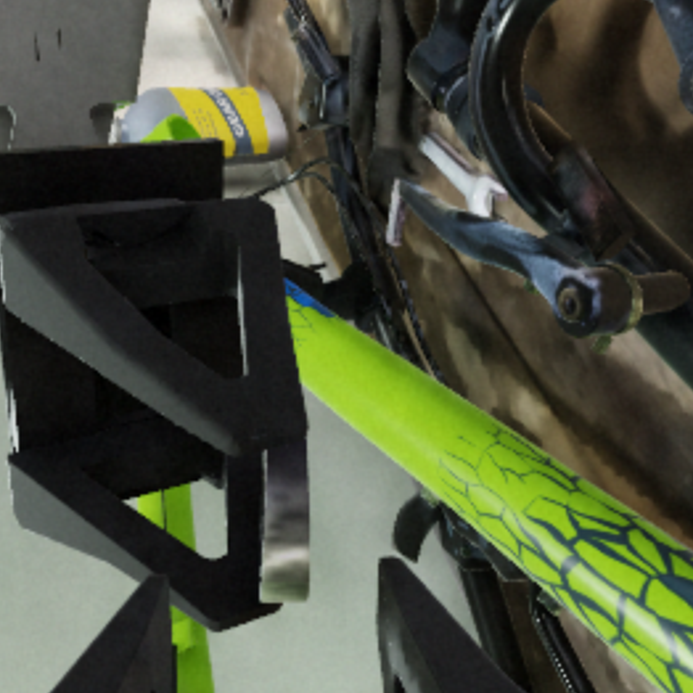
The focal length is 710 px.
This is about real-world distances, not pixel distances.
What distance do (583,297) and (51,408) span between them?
0.165 metres

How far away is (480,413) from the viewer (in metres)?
0.326

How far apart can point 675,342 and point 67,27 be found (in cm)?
24.7

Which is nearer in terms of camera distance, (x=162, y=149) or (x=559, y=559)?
(x=162, y=149)

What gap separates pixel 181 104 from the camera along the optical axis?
0.718 m

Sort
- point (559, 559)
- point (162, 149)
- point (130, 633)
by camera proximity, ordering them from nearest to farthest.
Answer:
point (130, 633)
point (162, 149)
point (559, 559)

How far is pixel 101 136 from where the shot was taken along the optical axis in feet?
0.856

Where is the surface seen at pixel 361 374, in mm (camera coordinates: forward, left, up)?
(355, -6, -12)

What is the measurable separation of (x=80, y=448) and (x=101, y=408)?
0.103ft

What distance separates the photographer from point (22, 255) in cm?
14.2

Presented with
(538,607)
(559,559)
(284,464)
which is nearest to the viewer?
(284,464)

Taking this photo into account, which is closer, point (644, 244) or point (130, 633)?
point (130, 633)

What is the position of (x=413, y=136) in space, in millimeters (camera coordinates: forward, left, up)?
(481, -45, 144)

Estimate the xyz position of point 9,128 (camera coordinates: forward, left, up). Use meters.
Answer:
(0.243, 0.125, 0.081)

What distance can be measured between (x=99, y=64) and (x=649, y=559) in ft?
0.852

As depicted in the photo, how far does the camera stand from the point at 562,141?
31.8cm

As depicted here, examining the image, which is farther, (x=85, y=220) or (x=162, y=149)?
(x=162, y=149)

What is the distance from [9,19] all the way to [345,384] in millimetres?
221

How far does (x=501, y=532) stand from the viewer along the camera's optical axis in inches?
11.79

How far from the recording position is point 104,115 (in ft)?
0.852

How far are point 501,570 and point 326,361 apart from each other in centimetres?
14.7

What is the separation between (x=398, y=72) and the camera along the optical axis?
0.467 meters

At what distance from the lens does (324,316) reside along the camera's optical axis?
1.281 feet
